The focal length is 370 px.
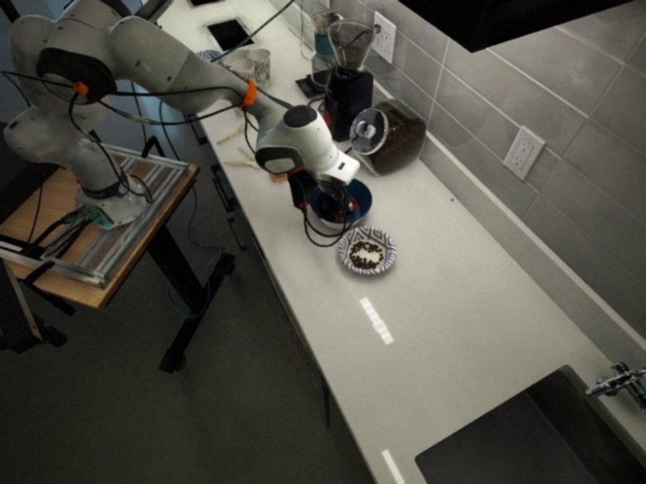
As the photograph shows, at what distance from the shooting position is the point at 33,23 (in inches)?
25.89

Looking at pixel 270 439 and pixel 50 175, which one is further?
pixel 270 439

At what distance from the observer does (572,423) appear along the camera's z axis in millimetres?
900

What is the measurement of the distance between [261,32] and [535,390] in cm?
177.6

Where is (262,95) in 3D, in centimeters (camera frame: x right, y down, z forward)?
(-13.7, -33.0, 84.0)

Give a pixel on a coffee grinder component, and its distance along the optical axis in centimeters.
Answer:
(357, 28), 102.9 centimeters

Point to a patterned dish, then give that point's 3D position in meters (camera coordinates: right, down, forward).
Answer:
(356, 235), at (0.091, -0.017, 1.023)

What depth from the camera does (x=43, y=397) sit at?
5.476 feet

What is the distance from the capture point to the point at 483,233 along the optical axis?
104.5 cm

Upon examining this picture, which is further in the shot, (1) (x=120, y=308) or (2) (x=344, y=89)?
(1) (x=120, y=308)

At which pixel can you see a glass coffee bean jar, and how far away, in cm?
(404, 144), 108.0 cm

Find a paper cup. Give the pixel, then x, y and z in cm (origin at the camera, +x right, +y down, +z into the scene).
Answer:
[262, 65], at (-22.8, -66.2, 139.6)

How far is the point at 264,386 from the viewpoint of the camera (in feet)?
5.495

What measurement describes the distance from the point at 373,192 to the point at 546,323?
57.3 cm

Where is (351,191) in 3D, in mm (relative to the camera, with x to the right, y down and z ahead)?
(84, -151, 1107)

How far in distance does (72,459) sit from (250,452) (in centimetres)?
72.7

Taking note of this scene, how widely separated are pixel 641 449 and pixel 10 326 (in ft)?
3.760

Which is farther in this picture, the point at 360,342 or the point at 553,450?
the point at 553,450

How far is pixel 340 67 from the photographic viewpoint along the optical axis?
3.655 ft

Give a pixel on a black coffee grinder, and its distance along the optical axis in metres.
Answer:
[346,90], 1.128 metres

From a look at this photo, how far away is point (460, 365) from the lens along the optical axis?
83.8 centimetres

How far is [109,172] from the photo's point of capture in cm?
103.3
